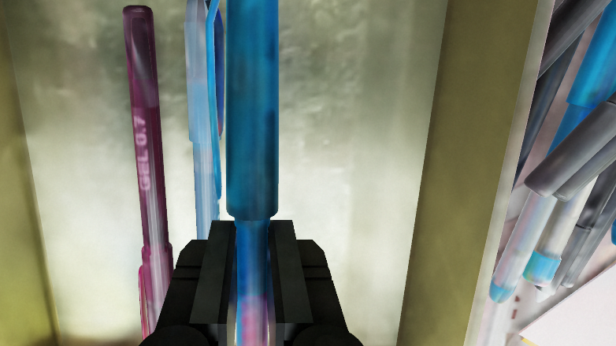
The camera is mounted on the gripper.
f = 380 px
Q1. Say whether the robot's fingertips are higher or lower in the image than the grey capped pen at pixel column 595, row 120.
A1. lower

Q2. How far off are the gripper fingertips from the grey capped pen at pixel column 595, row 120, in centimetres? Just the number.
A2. 12.9

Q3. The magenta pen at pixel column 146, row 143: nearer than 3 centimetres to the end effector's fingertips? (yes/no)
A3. no

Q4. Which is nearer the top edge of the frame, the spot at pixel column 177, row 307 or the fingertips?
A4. the fingertips

